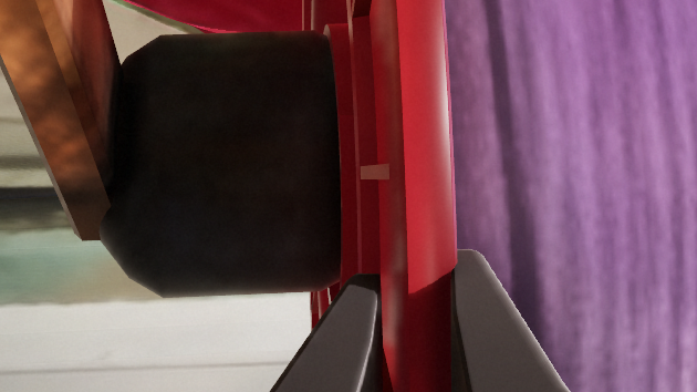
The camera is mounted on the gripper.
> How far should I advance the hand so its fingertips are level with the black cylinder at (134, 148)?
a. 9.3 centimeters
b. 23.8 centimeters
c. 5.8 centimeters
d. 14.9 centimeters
c. 5.8 centimeters
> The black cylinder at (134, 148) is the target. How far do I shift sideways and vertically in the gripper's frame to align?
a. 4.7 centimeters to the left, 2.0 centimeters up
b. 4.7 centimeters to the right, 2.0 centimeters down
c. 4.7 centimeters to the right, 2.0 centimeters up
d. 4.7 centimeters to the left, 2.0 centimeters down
d. 4.7 centimeters to the left, 2.0 centimeters down
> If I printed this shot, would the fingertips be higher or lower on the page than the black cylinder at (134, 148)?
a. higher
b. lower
b. lower
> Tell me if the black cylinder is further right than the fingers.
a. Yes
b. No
b. No
